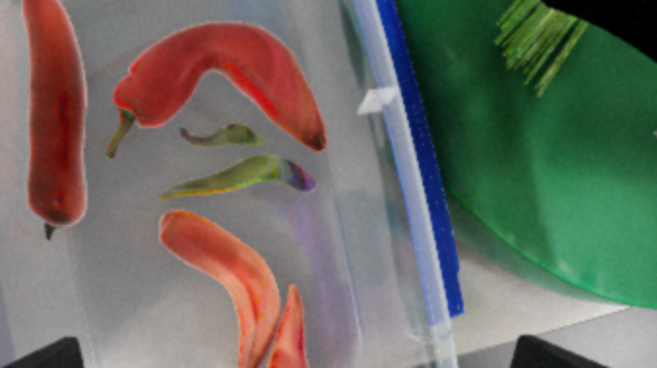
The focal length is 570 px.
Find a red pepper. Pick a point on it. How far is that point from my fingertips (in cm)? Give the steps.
Where the fingertips would meet: at (301, 364), depth ~ 12.3 cm
Red pepper: at (233, 258), depth ~ 33.4 cm
Ahead = object depth - fingertip depth = 33.4 - 12.3 = 21.1 cm
Right of the fingertips ~ -3.1 cm
Down from the fingertips ~ -1.4 cm
Total distance = sqrt(ahead**2 + right**2 + down**2) = sqrt(21.1**2 + (-3.1)**2 + (-1.4)**2) = 21.4 cm
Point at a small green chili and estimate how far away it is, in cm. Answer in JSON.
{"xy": [247, 134], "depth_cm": 35.2}
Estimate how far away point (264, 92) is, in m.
0.33
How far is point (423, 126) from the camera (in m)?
0.30
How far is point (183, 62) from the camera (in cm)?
32.6
